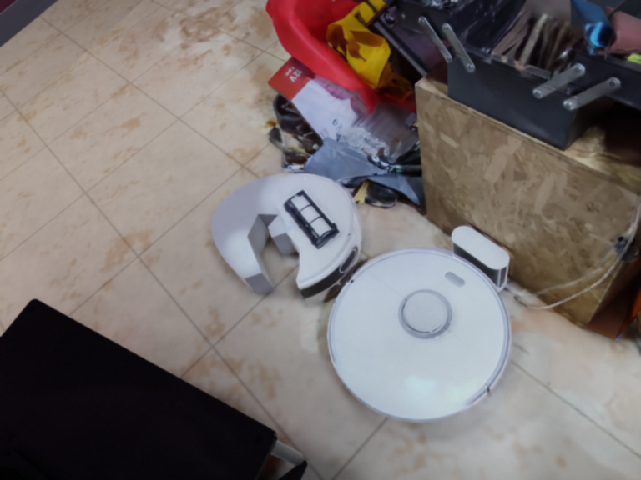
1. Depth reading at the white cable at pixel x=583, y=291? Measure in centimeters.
The camera is separated from the white cable at pixel x=583, y=291 by 73.8 centimeters.
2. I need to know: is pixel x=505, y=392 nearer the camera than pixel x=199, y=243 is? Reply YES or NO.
YES
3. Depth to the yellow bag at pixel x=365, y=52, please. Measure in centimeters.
Looking through the camera, the yellow bag at pixel x=365, y=52 is about 108.8 centimeters away.
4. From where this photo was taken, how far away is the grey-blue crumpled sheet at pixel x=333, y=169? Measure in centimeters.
The grey-blue crumpled sheet at pixel x=333, y=169 appears at a camera distance of 119.8 centimeters.
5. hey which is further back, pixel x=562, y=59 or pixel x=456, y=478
Depth comparison of pixel x=562, y=59 and pixel x=456, y=478: the farther is pixel x=456, y=478.
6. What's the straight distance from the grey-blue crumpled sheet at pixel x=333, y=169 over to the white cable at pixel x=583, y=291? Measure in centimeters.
distance from the grey-blue crumpled sheet at pixel x=333, y=169 to the white cable at pixel x=583, y=291 is roughly 66.6 centimeters
